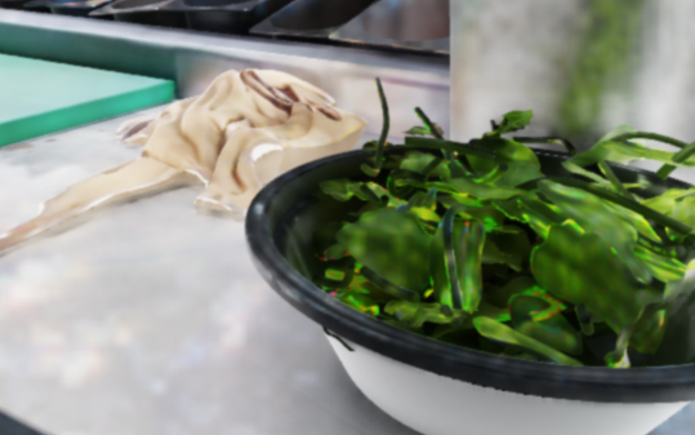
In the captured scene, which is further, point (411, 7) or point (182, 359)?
point (411, 7)

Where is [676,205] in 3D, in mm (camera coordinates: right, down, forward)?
(105, -4, 214)

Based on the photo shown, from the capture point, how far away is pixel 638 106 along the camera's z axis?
0.280m

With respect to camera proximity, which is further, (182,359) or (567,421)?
(182,359)

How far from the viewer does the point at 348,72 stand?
19.69 inches

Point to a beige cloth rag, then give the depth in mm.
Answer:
(264, 123), 438 mm

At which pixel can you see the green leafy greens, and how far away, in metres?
(495, 294), 0.204 metres

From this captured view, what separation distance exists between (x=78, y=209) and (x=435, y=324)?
0.214 m

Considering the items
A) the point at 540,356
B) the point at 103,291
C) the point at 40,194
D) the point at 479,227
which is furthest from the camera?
the point at 40,194

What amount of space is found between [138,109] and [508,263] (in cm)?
40.4

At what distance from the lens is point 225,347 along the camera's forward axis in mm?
238

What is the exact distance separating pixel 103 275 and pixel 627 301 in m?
0.209

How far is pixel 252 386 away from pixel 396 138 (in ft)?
1.014

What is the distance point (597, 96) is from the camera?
0.282 m

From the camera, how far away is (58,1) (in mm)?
721

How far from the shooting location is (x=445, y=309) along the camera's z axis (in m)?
0.162

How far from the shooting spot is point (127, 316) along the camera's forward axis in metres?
0.253

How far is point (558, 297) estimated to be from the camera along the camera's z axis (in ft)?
0.619

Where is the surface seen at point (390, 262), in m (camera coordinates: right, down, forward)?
(0.013, 0.013, 0.198)
